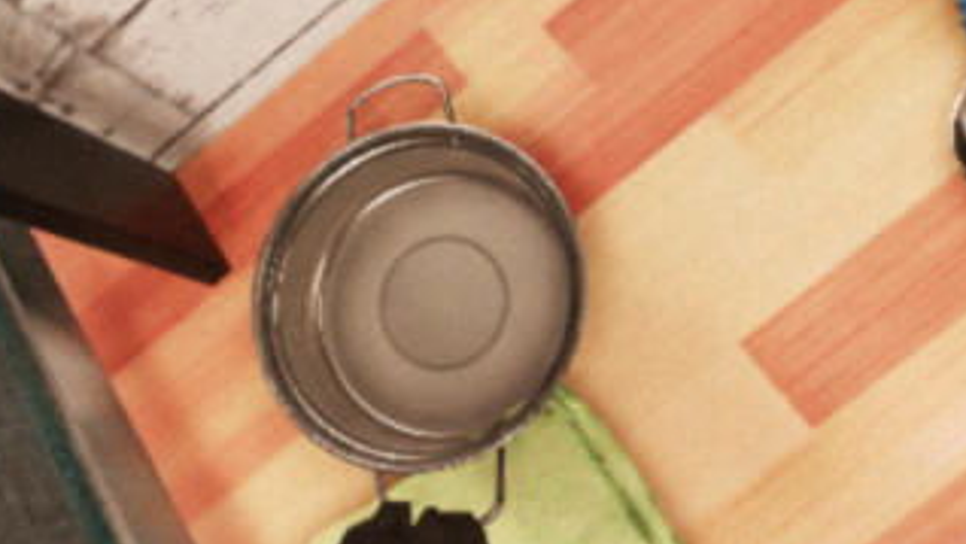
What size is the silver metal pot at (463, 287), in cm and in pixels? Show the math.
True span: about 10.0 cm
Edges: (342, 458), (496, 137)
Apparent span = sqrt((496 - 342)^2 + (458 - 137)^2) = 356 px
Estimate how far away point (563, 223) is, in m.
0.208
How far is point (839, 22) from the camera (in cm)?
22.8
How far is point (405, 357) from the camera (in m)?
0.236
